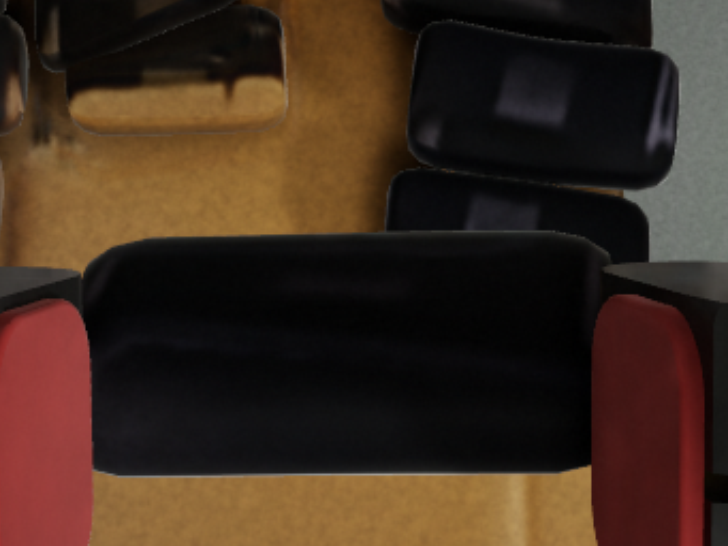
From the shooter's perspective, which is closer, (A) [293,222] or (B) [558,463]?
(B) [558,463]

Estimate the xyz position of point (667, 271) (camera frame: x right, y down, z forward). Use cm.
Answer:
(3.7, 0.0, 17.1)

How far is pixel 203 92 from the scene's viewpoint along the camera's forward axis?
41.1 centimetres

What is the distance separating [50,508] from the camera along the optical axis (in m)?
0.157

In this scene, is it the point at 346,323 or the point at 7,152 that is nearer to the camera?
the point at 346,323

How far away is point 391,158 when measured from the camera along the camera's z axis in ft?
1.382

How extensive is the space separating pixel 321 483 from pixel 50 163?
0.128 m

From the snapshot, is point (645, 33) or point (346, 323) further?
point (645, 33)

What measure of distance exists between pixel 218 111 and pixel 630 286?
0.869 feet

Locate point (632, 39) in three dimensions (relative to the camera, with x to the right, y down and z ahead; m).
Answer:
(0.081, -0.070, 0.417)

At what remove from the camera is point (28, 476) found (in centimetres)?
15.1

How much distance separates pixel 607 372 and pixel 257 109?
0.263 m

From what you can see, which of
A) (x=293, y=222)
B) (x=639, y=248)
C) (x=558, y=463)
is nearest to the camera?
(x=558, y=463)

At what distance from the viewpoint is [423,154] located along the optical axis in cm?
39.1

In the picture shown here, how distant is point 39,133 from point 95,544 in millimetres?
126

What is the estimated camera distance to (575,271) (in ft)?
0.626

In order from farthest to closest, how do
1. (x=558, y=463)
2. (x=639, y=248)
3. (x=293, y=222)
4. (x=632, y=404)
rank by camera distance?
(x=293, y=222) → (x=639, y=248) → (x=558, y=463) → (x=632, y=404)

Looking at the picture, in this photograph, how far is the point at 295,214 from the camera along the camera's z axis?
0.417 metres

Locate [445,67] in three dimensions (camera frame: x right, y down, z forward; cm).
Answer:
(2.3, -5.8, 38.8)

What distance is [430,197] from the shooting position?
1.258 ft

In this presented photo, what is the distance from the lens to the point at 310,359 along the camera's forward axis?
0.180 m

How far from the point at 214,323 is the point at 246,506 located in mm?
218

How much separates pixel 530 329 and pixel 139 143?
262 mm
